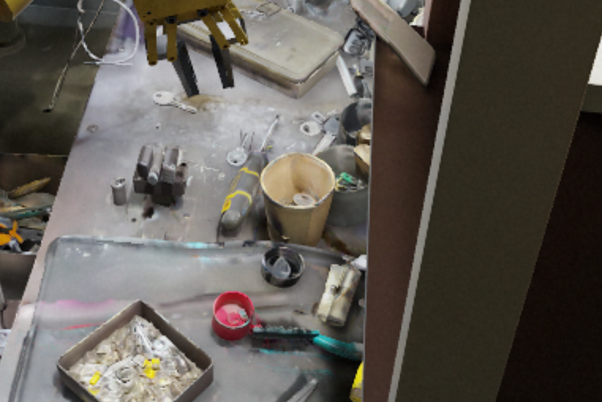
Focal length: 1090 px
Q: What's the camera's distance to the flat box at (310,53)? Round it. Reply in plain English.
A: The distance between the lens and the flat box at (310,53) is 1.27 metres.
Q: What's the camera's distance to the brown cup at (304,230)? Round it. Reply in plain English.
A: The distance between the lens and the brown cup at (304,230) is 1.05 metres.
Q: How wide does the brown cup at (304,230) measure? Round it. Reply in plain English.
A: The width across the brown cup at (304,230) works out to 0.07 metres.
